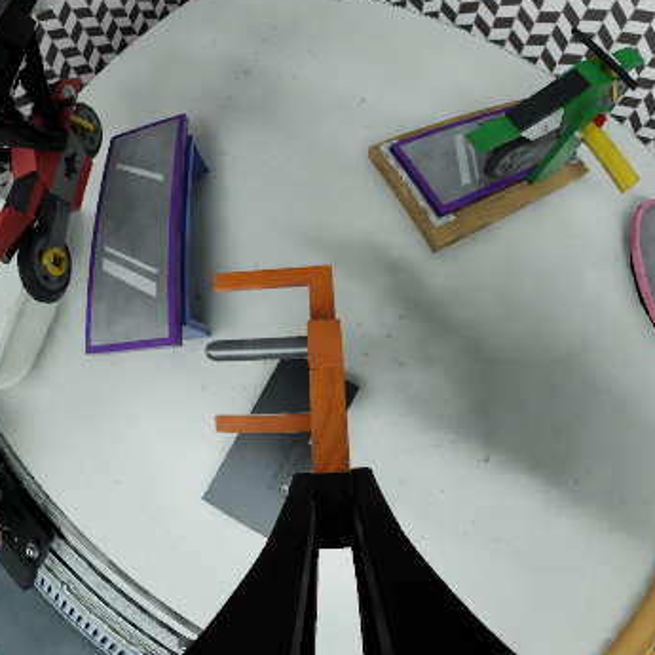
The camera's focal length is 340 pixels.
**find the forward offset of the yellow octagonal cylinder from the fingertips along the approach axis
Report lengths in inches. Roughly is fine.**
5

**How far should I advance the hand so its fingertips are level with the dirt bike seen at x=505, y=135 (inches)? Roughly is fine.**
5

**Is the closest approach of the TCP's axis to the mirror seen at x=122, y=230 within 2 in?**
No

**What's the camera's distance to the mirror seen at x=122, y=230 (inches)? Roughly is fine.**
8

**How far apart sideways are the gripper tips and the dirt bike, and in what direction (inches)? Roughly is fine.**
right 4

**what in-plane offset gets the end effector aligned with the toy motorcycle seen at x=57, y=185 in the wrist cam view
Report lengths in inches. Roughly is fine.**
left 6, up 3

**Does the hand have to go higher or lower in its camera image to point at the yellow octagonal cylinder?**
up

